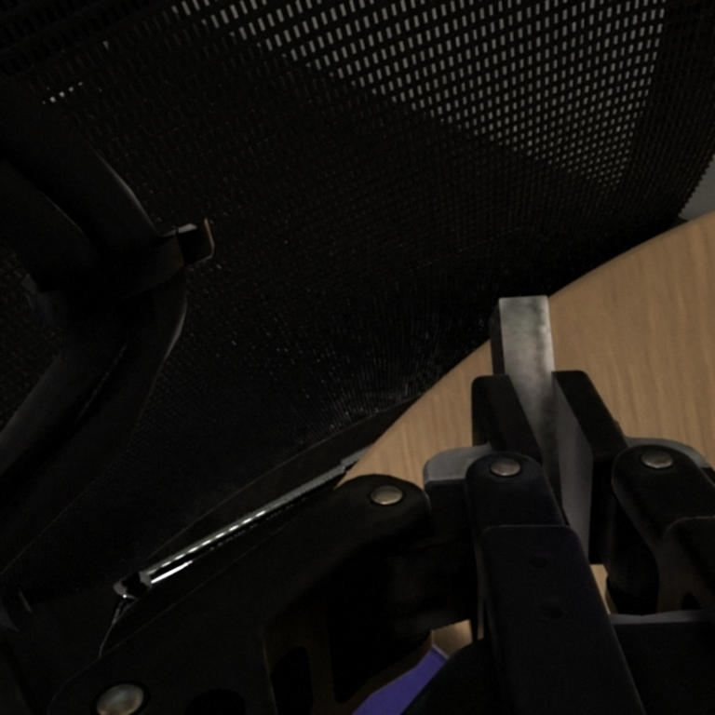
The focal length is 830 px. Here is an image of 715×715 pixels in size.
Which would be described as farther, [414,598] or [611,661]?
[414,598]

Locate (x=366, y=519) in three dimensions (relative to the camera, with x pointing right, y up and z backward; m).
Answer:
(0.001, -0.022, -0.114)

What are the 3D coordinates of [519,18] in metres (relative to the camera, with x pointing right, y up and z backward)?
(0.166, 0.347, -0.853)

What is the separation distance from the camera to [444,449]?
37.7cm

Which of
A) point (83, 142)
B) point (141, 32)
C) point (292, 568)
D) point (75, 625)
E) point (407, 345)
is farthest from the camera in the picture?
point (75, 625)

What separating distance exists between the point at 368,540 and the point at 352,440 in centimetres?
100.7

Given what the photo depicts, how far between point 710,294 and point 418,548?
1.037ft

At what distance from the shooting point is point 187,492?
1.725 ft

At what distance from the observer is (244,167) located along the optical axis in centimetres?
29.2

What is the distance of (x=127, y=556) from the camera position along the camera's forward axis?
1.858 ft

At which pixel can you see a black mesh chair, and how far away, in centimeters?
[235,442], 48.1 centimeters

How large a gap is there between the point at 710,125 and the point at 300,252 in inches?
7.06

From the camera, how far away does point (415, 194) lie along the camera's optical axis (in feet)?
1.100

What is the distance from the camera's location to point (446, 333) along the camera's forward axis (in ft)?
1.570

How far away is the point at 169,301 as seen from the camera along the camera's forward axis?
0.065m

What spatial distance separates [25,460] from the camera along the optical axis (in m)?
0.061

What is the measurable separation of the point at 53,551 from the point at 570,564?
40.7cm

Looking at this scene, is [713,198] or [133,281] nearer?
[133,281]
